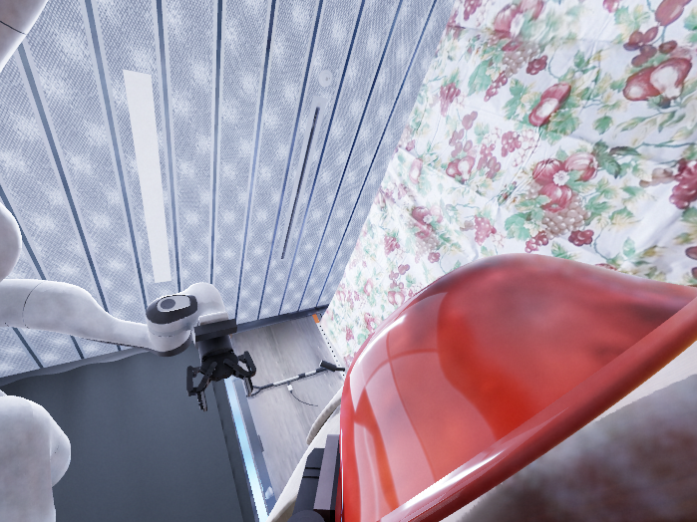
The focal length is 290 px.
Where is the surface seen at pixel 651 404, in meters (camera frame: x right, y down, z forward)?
(0.132, 0.063, 0.128)

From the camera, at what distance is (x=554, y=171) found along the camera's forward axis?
700 millimetres

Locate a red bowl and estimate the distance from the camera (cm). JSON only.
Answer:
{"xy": [432, 420], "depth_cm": 7.1}

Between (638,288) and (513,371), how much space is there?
4.5 cm

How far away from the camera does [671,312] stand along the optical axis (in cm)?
6.6

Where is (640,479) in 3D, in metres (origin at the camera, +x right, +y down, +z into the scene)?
(0.079, 0.060, 0.080)

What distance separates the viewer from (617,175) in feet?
2.000

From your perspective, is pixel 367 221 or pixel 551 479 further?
pixel 367 221

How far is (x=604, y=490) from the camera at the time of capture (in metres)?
0.086

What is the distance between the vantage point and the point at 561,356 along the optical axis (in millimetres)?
64

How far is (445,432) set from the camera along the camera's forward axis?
6.7cm

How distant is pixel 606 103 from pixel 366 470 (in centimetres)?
85.2

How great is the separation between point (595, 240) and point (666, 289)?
0.741m

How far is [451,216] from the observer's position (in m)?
0.958

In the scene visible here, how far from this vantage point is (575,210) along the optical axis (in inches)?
26.61

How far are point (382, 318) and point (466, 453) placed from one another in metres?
1.260

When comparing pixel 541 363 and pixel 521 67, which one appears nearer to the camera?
pixel 541 363

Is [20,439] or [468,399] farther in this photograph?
[20,439]
